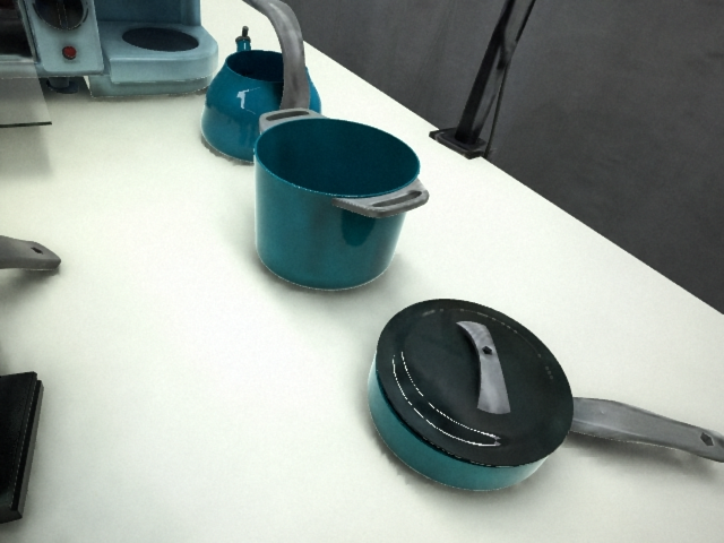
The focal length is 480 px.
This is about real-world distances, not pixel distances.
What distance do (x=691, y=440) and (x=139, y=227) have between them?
15.20 inches

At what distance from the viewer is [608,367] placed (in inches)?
13.29

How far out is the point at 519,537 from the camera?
23.7cm

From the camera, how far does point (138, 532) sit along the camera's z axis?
0.21 m

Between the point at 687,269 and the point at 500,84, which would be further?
the point at 687,269

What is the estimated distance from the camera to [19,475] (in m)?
0.21

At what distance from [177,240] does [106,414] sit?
14.7cm

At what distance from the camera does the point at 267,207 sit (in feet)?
1.03

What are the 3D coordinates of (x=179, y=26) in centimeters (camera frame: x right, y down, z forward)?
(-22.1, -29.6, 58.3)

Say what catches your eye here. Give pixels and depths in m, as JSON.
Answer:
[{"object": "teal pot", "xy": [321, 236], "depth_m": 0.307}]

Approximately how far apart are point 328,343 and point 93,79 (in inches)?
15.29

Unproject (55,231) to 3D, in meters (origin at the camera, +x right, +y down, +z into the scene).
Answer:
(-0.218, -0.029, 0.343)

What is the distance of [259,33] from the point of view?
0.77 meters

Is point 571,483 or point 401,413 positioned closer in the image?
point 401,413

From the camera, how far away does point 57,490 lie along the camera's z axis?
0.22 m

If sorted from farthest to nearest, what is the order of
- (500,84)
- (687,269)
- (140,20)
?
(687,269)
(140,20)
(500,84)

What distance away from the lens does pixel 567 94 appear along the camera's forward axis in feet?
2.34

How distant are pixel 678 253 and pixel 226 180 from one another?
1.955ft
